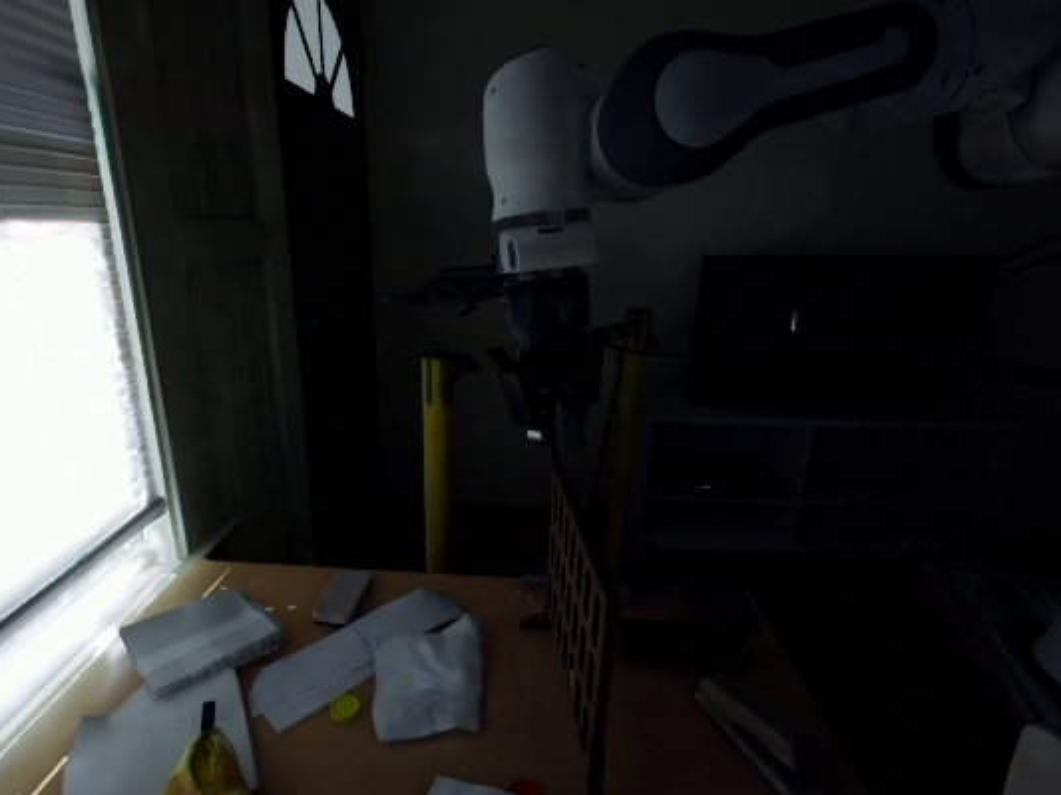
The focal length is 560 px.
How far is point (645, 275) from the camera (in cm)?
222.1
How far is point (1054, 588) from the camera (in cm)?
82.5
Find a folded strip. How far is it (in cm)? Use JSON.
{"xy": [299, 708], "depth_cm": 64.4}
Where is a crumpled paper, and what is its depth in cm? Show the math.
Position in the image: (428, 678)
Edges: (376, 682), (481, 672)
Size in pixels = √((481 − 376)² + (682 − 672)²) = 105 px
True size ≈ 12.8 cm
Depth = focal length × true size ÷ size in pixels = 560 × 12.8 ÷ 105 = 68.3 cm
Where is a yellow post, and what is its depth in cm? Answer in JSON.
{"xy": [436, 445], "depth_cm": 115.3}
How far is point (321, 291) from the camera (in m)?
1.693
